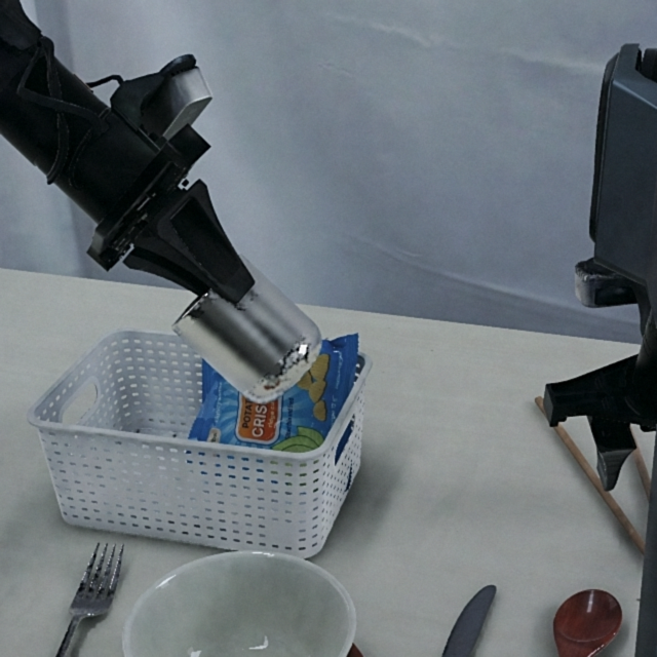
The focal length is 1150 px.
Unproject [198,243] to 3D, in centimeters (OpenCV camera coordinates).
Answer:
(-8.0, -5.2, 71.0)

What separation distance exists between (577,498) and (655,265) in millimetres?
525

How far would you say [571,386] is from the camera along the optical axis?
72.4cm

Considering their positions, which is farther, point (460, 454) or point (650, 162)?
point (460, 454)

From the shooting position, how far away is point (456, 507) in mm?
832

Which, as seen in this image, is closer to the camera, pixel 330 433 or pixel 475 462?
pixel 330 433

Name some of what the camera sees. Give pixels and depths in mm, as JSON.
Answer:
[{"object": "brown wooden spoon", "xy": [580, 632], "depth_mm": 705}, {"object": "brown wooden chopstick", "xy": [559, 428], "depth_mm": 908}, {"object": "white basket", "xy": [227, 516], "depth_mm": 781}, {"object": "silver metal knife", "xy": [464, 646], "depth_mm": 699}, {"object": "silver metal cup", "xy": [273, 345], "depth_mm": 722}, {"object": "silver metal fork", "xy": [98, 606], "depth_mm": 747}]

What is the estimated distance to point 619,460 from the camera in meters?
0.737

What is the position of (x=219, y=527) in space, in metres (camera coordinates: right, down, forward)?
(-0.075, 0.136, 0.788)

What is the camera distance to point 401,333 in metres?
1.079

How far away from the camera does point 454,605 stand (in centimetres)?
73.9

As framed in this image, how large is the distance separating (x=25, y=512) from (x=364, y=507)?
0.249 meters

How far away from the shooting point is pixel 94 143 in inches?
26.77

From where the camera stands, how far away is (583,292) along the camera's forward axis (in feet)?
2.443

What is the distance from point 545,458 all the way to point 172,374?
29.7 cm

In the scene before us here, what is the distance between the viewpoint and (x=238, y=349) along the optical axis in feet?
2.368

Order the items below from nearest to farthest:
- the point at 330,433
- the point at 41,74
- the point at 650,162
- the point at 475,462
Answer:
the point at 650,162 → the point at 41,74 → the point at 330,433 → the point at 475,462

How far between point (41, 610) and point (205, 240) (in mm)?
265
